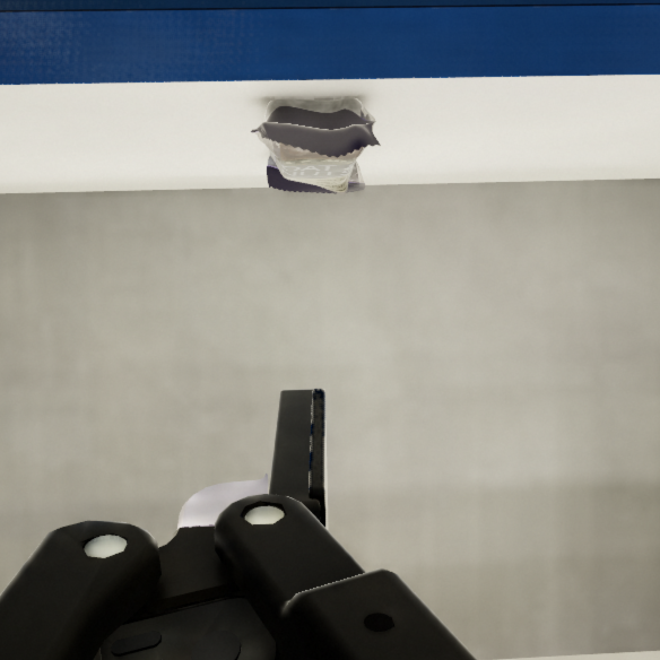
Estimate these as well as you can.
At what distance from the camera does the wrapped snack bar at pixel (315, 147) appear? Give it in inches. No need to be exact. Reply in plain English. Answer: The depth is 13 inches.
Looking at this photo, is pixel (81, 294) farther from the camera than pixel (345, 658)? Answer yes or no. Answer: Yes
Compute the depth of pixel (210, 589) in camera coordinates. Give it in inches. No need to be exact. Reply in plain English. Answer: Maybe 5 inches.
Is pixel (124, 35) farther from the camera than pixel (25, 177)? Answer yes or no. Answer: No
